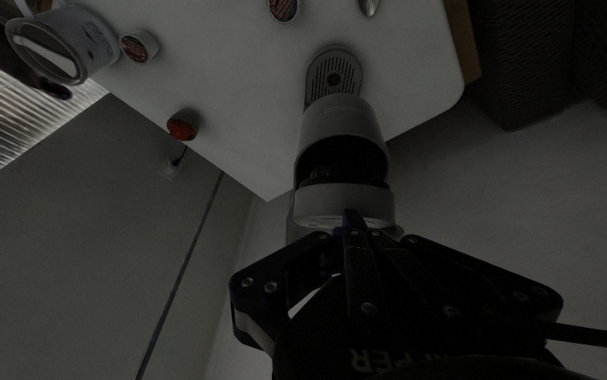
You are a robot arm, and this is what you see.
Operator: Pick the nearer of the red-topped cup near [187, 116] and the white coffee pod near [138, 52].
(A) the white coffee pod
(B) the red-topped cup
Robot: (A) the white coffee pod
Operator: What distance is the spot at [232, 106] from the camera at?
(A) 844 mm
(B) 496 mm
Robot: (B) 496 mm
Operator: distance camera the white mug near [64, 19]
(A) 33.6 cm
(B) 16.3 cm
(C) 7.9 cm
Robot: (A) 33.6 cm
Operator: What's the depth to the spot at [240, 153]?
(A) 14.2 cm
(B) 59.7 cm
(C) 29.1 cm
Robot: (B) 59.7 cm
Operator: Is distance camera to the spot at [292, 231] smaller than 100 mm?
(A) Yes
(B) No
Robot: (B) No
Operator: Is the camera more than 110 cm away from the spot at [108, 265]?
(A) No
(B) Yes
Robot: (A) No
